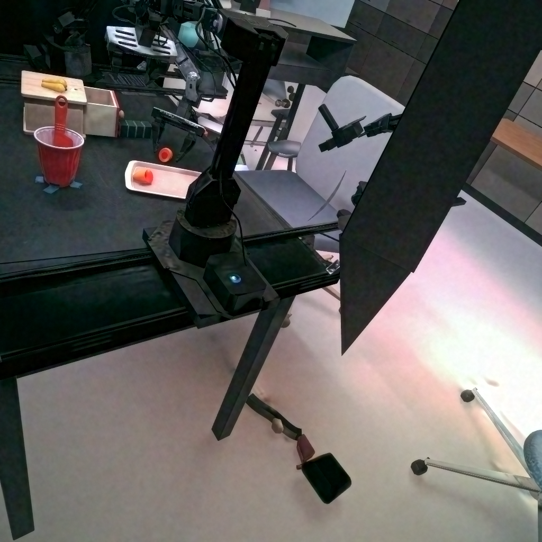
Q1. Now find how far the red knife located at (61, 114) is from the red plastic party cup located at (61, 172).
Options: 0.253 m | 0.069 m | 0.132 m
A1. 0.132 m

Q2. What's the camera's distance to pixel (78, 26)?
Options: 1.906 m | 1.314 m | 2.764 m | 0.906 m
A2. 1.314 m

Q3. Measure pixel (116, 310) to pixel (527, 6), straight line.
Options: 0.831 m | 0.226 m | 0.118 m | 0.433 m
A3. 0.831 m

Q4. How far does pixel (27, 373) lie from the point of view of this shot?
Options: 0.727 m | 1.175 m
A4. 0.727 m

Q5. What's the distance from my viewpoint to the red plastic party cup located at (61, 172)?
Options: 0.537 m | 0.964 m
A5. 0.964 m

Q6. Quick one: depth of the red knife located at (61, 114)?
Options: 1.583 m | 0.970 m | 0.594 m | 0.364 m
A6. 0.970 m

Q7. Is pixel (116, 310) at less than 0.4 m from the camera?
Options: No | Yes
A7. No

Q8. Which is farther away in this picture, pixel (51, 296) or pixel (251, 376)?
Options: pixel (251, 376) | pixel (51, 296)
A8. pixel (251, 376)

